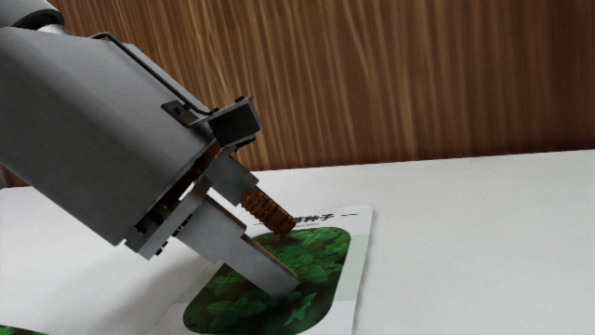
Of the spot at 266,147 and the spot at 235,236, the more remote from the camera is the spot at 266,147.
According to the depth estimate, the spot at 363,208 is 0.299 m from the camera.
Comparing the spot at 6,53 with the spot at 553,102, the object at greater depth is the spot at 553,102.
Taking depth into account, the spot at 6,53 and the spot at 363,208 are 0.234 m apart.
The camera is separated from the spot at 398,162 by 0.418 m.
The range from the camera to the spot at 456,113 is 0.389 m.
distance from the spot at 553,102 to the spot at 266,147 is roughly 0.319 m
